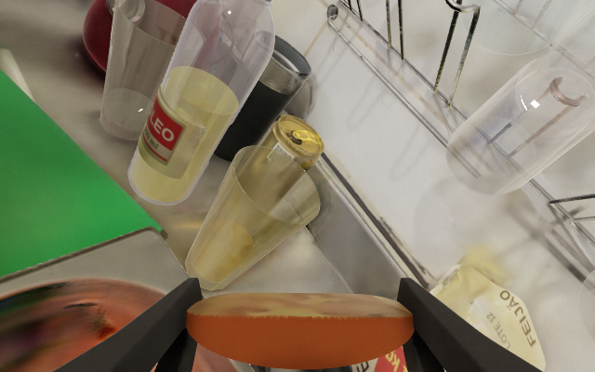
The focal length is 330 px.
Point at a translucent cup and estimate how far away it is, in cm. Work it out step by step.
Position in the image: (270, 199)
Edge pixels: (188, 252), (300, 166)
Span in the image = √((300 - 188)² + (252 - 166)²) = 141 px
Real span ≈ 13.7 cm
Distance = focal length · real span / span in the image = 330 · 13.7 / 141 = 32.1 cm
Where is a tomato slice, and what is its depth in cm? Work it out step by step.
Position in the image: (250, 332)
Edge pixels: (187, 331), (413, 331)
Span in the image = 413 - 187 = 226 px
Real span ≈ 6.1 cm
Distance = focal length · real span / span in the image = 330 · 6.1 / 226 = 8.9 cm
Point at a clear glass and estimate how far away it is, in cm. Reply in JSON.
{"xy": [555, 109], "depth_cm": 16.7}
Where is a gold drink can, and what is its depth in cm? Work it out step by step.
Position in the image: (304, 136)
Edge pixels: (270, 127), (320, 155)
Span in the image = √((320 - 270)² + (155 - 127)²) = 57 px
Real span ≈ 5.5 cm
Distance = focal length · real span / span in the image = 330 · 5.5 / 57 = 31.8 cm
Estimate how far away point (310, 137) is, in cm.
33.2
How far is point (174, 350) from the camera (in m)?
0.092
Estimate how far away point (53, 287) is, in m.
0.182
